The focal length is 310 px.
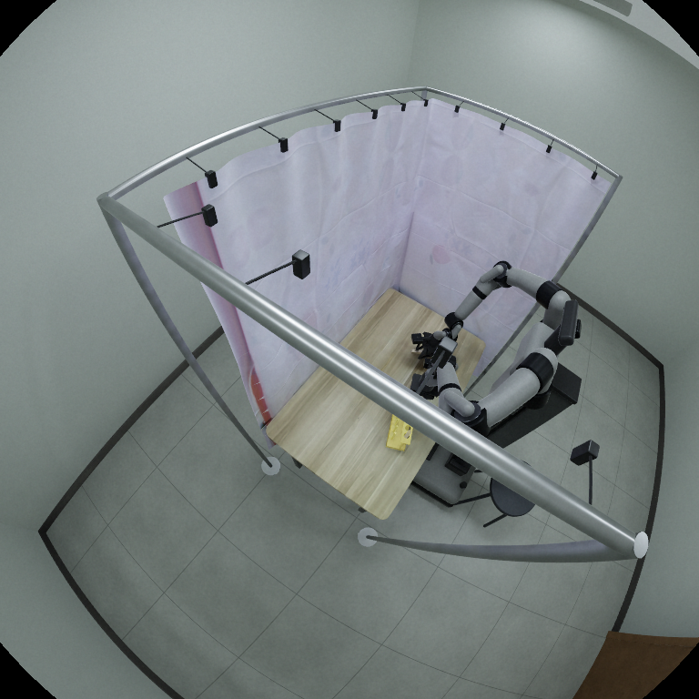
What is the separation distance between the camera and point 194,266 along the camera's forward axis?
248 mm

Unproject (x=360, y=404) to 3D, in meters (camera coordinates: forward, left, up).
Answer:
(1.297, -0.047, -0.230)

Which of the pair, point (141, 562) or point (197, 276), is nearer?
point (197, 276)

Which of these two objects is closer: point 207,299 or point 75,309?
point 75,309

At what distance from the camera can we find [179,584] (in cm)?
132.9

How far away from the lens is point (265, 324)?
0.740 feet

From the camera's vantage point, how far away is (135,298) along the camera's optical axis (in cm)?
144.7

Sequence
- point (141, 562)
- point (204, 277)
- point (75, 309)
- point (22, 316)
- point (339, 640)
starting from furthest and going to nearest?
point (141, 562), point (339, 640), point (75, 309), point (22, 316), point (204, 277)

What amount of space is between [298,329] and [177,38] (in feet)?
5.244

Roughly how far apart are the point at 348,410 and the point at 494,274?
78.5 centimetres

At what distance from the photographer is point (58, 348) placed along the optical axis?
1.107 meters

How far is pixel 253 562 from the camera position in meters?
1.481

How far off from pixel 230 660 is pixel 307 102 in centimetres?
352.0

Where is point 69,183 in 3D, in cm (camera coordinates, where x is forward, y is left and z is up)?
(79.1, 114.7, 68.1)

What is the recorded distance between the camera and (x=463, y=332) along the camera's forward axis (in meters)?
1.541

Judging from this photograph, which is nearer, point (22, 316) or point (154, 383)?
point (22, 316)

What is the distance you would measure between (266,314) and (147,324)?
1.815 meters

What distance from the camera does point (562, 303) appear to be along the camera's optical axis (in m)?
0.809

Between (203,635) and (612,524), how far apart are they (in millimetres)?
2153

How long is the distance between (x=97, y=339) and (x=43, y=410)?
0.538 meters

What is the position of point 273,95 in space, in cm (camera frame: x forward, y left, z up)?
(138.1, 44.5, 149.0)

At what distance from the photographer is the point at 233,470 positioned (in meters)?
1.780

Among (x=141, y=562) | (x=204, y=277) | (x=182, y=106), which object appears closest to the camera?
(x=204, y=277)
